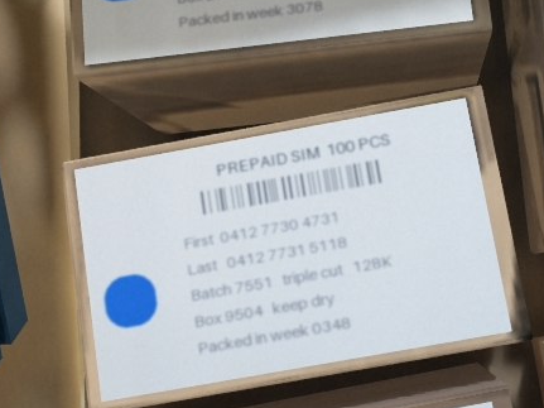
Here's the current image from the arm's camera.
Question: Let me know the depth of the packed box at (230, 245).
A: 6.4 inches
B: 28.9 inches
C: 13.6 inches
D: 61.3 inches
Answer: A

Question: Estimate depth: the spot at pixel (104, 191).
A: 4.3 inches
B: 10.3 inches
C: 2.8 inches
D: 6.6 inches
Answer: D

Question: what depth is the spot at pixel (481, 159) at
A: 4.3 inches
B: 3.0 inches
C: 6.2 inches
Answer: C

